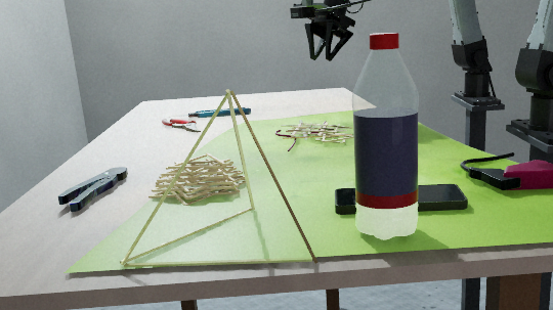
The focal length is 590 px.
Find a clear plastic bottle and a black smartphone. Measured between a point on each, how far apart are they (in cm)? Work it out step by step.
Clear plastic bottle: at (397, 132), depth ≈ 59.8 cm
Black smartphone: at (433, 203), depth ≈ 72.0 cm
Gap across the image ≈ 9.2 cm
Depth gap = 72.0 − 59.8 = 12.2 cm
Straight-line distance = √(gap across the image² + depth gap²) = √(9.2² + 12.2²) = 15.3 cm
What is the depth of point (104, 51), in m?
2.615
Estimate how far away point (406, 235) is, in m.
0.649
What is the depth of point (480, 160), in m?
0.929
